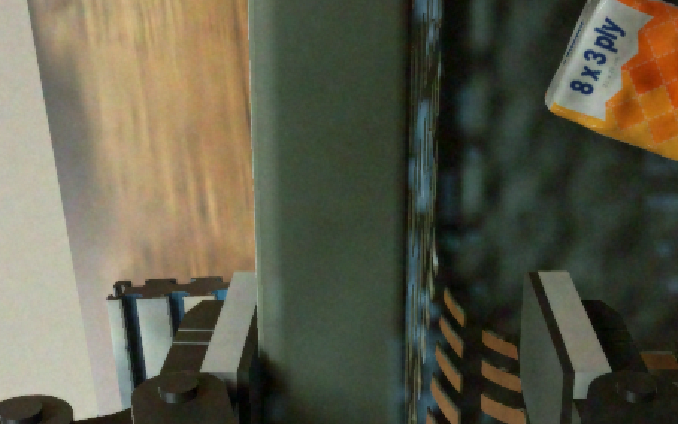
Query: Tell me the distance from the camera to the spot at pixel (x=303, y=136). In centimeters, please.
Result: Looks like 14.4 centimetres.
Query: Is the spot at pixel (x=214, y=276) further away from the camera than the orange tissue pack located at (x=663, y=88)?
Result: yes
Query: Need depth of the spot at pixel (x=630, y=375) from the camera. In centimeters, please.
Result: Depth: 14.0 centimetres.
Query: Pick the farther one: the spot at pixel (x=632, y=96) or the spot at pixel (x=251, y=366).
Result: The spot at pixel (x=632, y=96), it's more distant.
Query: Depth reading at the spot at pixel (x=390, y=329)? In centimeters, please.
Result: The camera is 15.6 centimetres from the spot at pixel (x=390, y=329).
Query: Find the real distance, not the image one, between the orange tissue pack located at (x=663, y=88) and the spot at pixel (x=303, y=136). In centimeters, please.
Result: Around 29.8 centimetres, point to point.
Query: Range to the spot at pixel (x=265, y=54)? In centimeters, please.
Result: Estimated at 13.9 centimetres.
